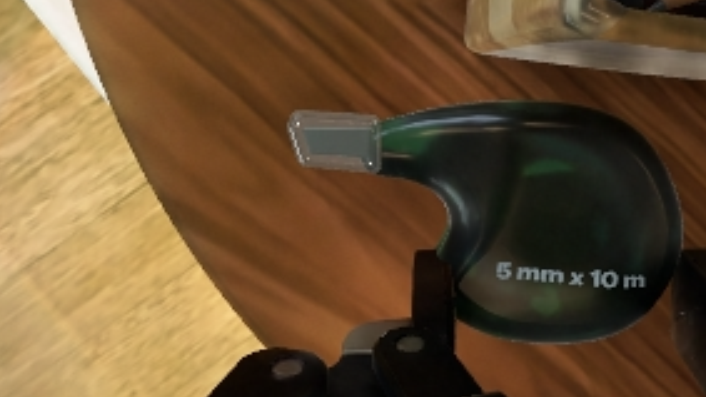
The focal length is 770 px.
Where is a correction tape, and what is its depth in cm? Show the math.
Pixel: (592, 198)
Edges: (485, 99), (485, 333)
Size in pixels = 333 − 99 = 234 px
Actual size ≈ 4.7 cm
Depth = focal length × actual size ÷ size in pixels = 770 × 4.7 ÷ 234 = 15.5 cm
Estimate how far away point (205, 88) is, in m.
0.211
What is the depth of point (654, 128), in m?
0.224
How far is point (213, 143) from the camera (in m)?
0.212
